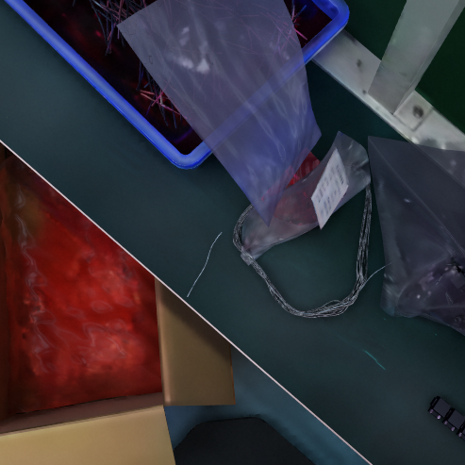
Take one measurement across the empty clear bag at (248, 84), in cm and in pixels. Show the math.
Actual size ≈ 12.7 cm
Opposite edges: (191, 126), (301, 48)
Size in pixels = √((301 - 191)² + (126 - 48)²) = 135 px
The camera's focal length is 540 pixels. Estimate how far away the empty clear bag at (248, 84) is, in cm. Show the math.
Distance from the camera = focal length · actual size / size in pixels = 540 · 12.7 / 135 = 50.8 cm
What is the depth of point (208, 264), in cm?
56.5
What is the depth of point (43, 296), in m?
1.136
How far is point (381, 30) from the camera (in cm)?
63.6
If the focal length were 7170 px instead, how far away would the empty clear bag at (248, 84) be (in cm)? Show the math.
Distance from the camera = focal length · actual size / size in pixels = 7170 · 12.7 / 135 = 674.5 cm
